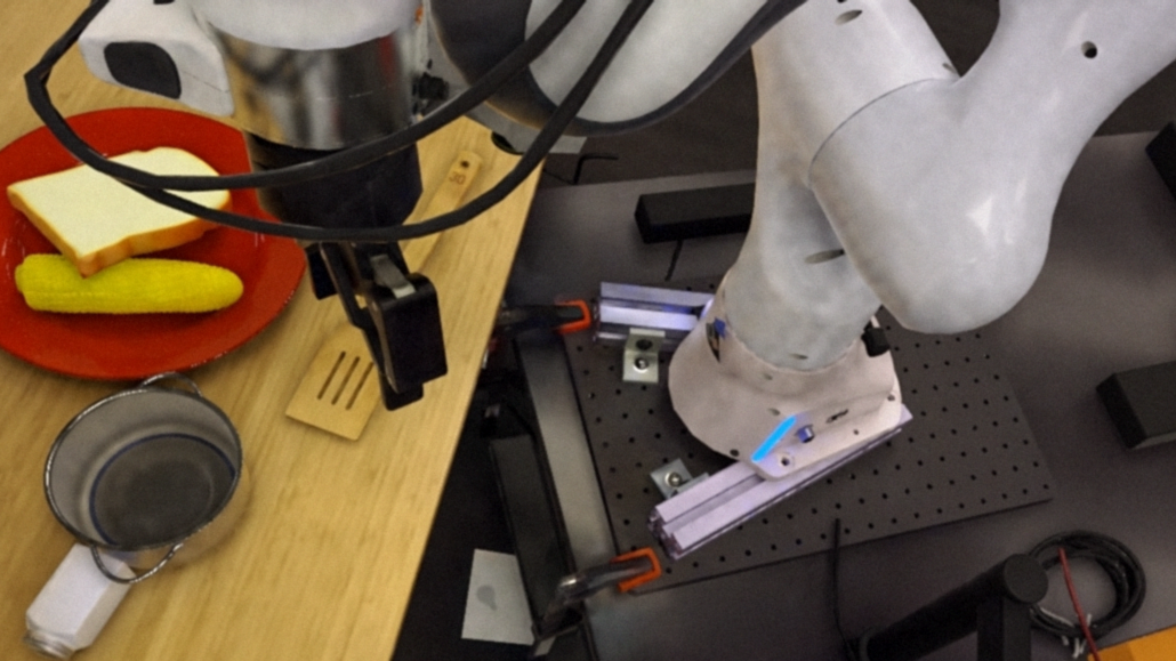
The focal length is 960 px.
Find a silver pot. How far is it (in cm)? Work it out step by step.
Position in the image: (166, 476)
Edges: (106, 396), (189, 561)
Apparent size = √((189 − 106)² + (561 − 396)²) = 185 px
Physical size ≈ 12.7 cm
Distance from the camera = focal length × physical size / apparent size = 960 × 12.7 / 185 = 65.9 cm
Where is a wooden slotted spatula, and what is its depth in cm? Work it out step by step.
Position in the image: (331, 421)
Edges: (310, 364), (378, 401)
Apparent size = √((378 − 310)² + (401 − 364)²) = 77 px
Physical size ≈ 6.1 cm
Distance from the camera = focal length × physical size / apparent size = 960 × 6.1 / 77 = 76.1 cm
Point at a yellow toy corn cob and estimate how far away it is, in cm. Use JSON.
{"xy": [39, 276], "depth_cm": 69.9}
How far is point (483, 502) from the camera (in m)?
1.611
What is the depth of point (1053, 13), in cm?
49.9
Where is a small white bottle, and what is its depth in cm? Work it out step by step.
Position in the image: (74, 603)
Edges: (43, 587), (102, 628)
Apparent size = √((102 − 43)² + (628 − 587)²) = 72 px
Physical size ≈ 4.7 cm
Distance from the camera = focal length × physical size / apparent size = 960 × 4.7 / 72 = 62.7 cm
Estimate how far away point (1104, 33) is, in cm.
49.8
